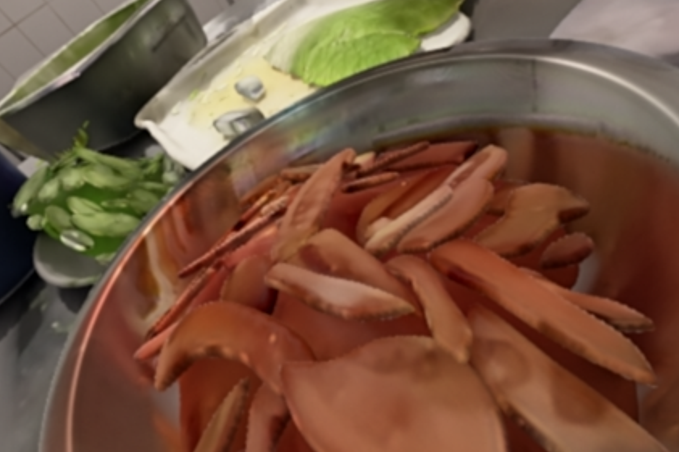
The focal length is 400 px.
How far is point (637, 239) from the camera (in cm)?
12.5
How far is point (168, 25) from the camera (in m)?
0.54
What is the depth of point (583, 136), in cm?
15.4
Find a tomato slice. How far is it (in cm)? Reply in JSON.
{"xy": [520, 301], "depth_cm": 10.0}
